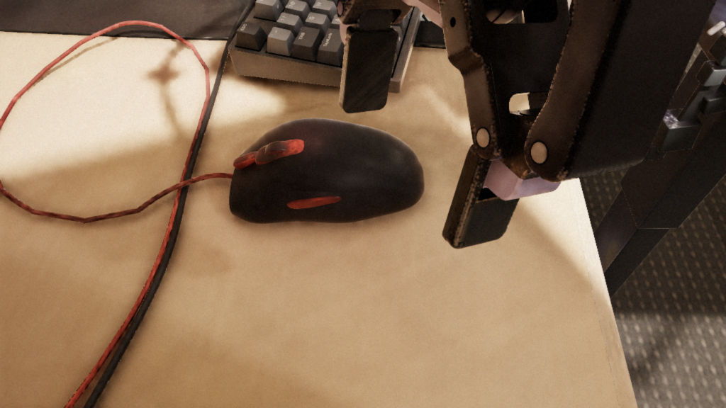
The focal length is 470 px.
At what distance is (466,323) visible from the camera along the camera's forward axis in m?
0.244

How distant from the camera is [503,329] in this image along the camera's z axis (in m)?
0.241

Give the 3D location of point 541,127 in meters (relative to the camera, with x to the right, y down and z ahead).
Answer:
(0.040, -0.017, 0.105)

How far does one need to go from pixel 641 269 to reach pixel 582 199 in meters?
0.961

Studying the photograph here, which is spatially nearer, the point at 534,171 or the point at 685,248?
the point at 534,171

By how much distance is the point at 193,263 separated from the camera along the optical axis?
0.275 m

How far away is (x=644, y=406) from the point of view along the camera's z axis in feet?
2.997

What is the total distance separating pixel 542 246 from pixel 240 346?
17.5cm

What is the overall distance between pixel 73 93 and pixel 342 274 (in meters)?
0.276

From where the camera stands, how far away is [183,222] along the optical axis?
0.293 metres

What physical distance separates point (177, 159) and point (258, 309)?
5.24 inches

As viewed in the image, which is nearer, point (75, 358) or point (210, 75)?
point (75, 358)

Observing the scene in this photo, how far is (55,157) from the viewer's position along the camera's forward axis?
1.091 ft

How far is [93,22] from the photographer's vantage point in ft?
1.408

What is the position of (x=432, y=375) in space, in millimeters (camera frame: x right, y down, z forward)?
(34, 84, 230)

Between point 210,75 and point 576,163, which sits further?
point 210,75

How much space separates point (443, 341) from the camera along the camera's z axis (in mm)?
239
